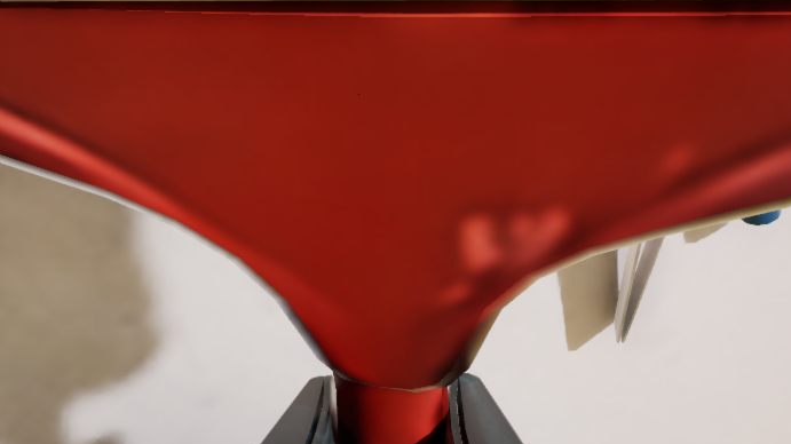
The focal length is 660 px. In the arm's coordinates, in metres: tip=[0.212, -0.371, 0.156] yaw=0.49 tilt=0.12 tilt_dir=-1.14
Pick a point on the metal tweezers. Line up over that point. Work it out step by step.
Metal tweezers: at (625, 316)
Going straight down, the gripper lands at: (394, 155)
Offset right in the image: about 0.061 m
Offset up in the image: about -0.049 m
Image right, in the arm's axes = (cos(yaw), sin(yaw)) = (cos(0.49), sin(0.49)) = (0.882, 0.471)
Image up, in the arm's axes = (-sin(yaw), cos(yaw)) = (-0.471, 0.882)
Move = offset right * image right + offset up * image up = 0.061 * (0.882, 0.471) + (-0.049) * (-0.471, 0.882) = (0.077, -0.014) m
New position = tip + move = (0.212, -0.371) + (0.077, -0.014) = (0.289, -0.385) m
Distance to move = sqrt(0.077^2 + (-0.014)^2) = 0.078 m
Lined up before the move (within 0.02 m)? 0.078 >= 0.02, so no
